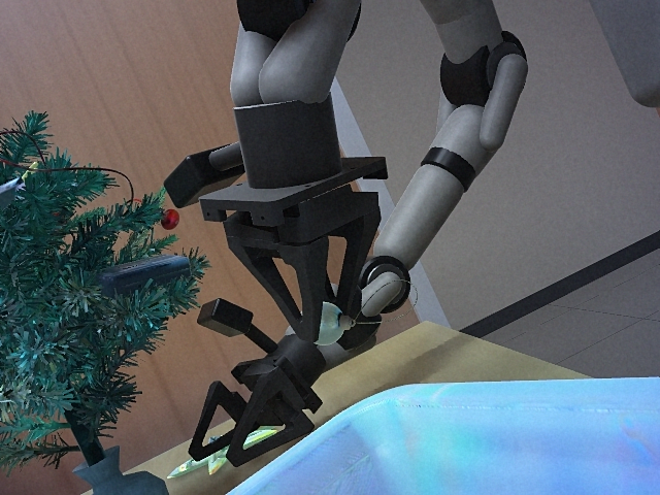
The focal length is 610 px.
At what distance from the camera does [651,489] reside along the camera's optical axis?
0.600 ft

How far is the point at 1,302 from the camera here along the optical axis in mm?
398

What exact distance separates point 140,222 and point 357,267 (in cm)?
22.8

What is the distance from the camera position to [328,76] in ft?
1.08

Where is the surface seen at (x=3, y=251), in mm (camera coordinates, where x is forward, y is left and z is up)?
(433, 231, -3)

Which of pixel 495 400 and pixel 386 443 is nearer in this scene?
pixel 495 400

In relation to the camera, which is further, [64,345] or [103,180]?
[103,180]

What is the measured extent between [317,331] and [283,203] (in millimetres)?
97

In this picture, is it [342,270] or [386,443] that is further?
[342,270]

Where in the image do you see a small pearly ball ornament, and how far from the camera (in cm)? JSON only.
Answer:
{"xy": [334, 317], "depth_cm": 38.1}

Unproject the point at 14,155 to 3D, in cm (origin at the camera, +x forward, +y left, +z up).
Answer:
(51.4, 26.5, 7.8)

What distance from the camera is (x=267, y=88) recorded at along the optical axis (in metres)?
0.33

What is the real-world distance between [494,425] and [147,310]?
257 millimetres

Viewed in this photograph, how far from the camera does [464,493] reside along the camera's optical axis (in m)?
0.26

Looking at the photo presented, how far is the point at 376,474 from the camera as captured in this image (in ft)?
0.96

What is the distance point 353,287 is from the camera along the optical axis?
1.265ft

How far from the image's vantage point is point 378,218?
0.37 m

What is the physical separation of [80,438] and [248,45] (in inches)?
13.73
